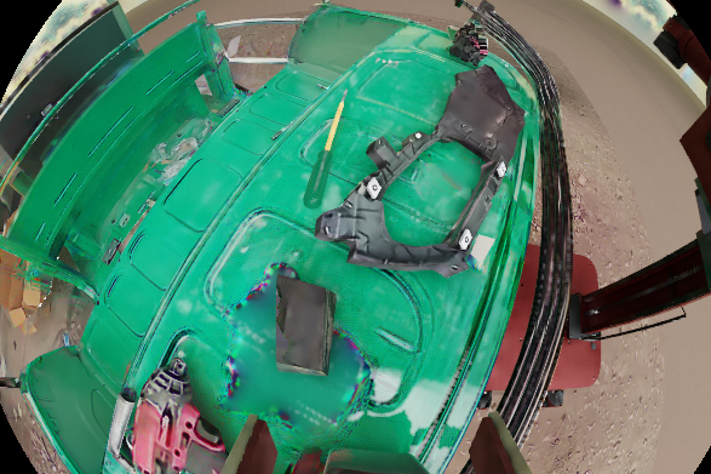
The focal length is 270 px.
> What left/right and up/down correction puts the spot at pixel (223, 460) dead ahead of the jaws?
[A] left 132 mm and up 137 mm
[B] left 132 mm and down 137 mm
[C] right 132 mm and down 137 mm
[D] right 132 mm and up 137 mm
[B] left 132 mm and down 137 mm
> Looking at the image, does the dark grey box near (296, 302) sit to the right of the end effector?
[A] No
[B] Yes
[A] No
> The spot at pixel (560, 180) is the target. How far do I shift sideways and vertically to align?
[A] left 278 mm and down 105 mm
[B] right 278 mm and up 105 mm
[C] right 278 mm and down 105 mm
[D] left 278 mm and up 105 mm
[B] right 278 mm and up 105 mm
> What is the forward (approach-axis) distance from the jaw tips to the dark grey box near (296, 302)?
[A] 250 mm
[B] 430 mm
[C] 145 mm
[C] 145 mm
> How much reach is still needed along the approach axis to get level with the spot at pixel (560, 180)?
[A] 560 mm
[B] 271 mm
[B] 271 mm
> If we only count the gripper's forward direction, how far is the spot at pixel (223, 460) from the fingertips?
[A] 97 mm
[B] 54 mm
[B] 54 mm
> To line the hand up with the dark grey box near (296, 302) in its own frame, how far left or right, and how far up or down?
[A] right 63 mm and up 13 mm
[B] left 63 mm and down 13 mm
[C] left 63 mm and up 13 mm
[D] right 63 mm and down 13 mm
[B] left 63 mm and down 13 mm
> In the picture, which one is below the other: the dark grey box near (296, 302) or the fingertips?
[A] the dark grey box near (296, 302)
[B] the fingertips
[B] the fingertips
